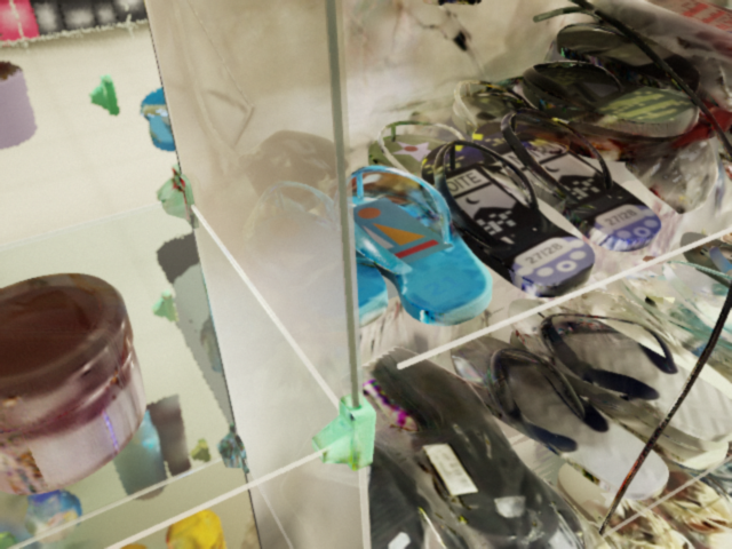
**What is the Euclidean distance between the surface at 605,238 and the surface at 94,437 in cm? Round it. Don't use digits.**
thirty-three centimetres

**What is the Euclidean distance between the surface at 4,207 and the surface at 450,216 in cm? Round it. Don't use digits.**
thirty-two centimetres

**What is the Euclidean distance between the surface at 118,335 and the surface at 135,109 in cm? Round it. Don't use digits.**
twenty-five centimetres

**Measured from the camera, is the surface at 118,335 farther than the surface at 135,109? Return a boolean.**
false

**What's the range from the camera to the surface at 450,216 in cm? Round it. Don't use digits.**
forty-four centimetres

